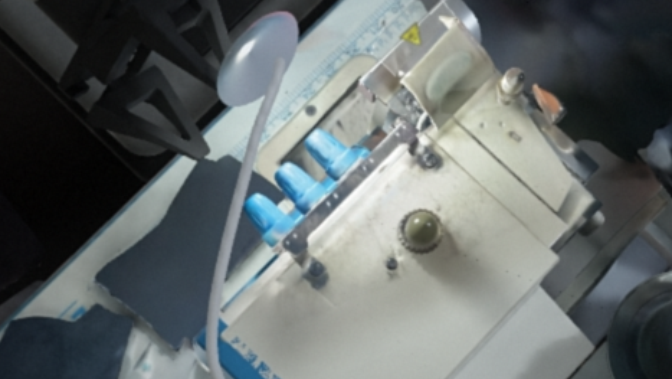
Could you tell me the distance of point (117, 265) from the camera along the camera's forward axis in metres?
1.075

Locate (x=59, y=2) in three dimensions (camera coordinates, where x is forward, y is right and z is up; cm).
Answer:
(91.4, -17.7, 12.0)

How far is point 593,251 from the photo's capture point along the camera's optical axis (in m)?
1.003

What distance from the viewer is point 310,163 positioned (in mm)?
1159

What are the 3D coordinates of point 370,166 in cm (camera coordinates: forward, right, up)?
(89.1, 2.2, 1.4)

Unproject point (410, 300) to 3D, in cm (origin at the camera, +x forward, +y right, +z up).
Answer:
(88.4, 4.7, -6.9)

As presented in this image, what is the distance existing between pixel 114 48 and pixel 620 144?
14.19 inches

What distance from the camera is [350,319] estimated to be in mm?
880

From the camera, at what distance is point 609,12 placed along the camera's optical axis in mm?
1037

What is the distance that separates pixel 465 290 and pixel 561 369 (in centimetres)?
13.1

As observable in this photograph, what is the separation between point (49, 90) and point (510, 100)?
3.489 feet

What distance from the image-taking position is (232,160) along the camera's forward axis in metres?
1.083

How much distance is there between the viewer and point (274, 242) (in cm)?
91.0

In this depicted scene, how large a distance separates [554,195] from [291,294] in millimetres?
179

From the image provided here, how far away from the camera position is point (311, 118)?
111.9cm

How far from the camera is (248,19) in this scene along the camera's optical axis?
1.751 meters
